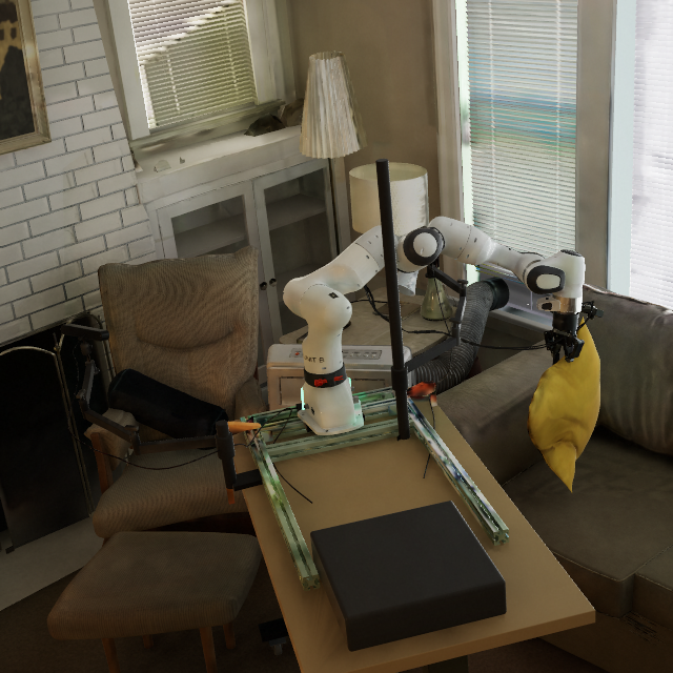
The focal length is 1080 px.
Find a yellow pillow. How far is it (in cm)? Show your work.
Pixel: (565, 416)
Edges: (545, 461), (590, 334)
Size in the image = √((590 - 545)² + (461 - 334)²) = 135 px
True size ≈ 41.6 cm
Depth = focal length × true size / size in the image = 1080 × 41.6 / 135 = 332.8 cm
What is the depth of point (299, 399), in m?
3.606
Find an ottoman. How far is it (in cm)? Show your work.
Pixel: (209, 574)
Edges: (55, 602), (243, 602)
Size in the image = 243 - 55 = 188 px
True size ≈ 56.1 cm
Depth = focal length × true size / size in the image = 1080 × 56.1 / 188 = 322.3 cm
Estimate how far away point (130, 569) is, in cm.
333.0
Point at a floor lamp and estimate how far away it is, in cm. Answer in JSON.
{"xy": [329, 89], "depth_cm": 437.8}
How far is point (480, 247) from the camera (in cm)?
307.6
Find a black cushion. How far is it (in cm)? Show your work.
Pixel: (127, 390)
Edges: (157, 429), (174, 389)
Size in the image = √((174 - 157)² + (429 - 389)²) = 43 px
True size ≈ 15.8 cm
Depth = focal length × true size / size in the image = 1080 × 15.8 / 43 = 396.8 cm
